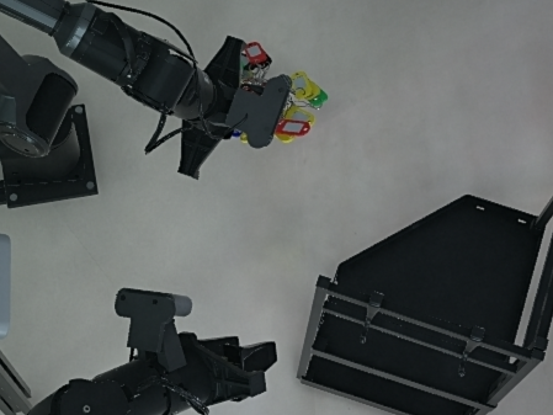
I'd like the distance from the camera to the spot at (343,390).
The depth is 1.42 m.
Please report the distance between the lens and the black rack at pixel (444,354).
About 1.29 m.
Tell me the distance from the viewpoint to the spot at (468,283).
Its depth is about 1.32 m.
